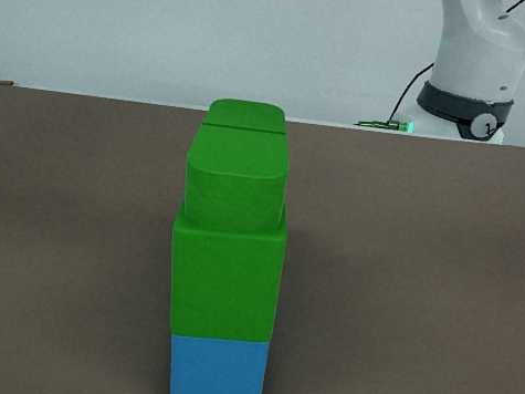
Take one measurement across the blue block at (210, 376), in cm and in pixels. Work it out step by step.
Real size ≈ 2.9 cm
Opposite edges: (171, 374), (262, 380)
Apparent size = √((262 − 171)² + (380 − 374)²) = 91 px
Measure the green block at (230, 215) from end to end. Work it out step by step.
Real size ≈ 7.8 cm
Opposite edges: (221, 339), (240, 99)
Apparent size = √((240 − 221)² + (339 − 99)²) = 241 px
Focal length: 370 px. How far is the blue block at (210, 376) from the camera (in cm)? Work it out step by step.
Depth = focal length × real size / apparent size = 370 × 2.9 / 91 = 11.8 cm
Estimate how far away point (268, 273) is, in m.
0.098
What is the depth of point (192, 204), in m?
0.093
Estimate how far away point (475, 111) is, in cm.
48.5
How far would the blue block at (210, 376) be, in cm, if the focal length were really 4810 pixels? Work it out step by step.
Depth = focal length × real size / apparent size = 4810 × 2.9 / 91 = 153.3 cm
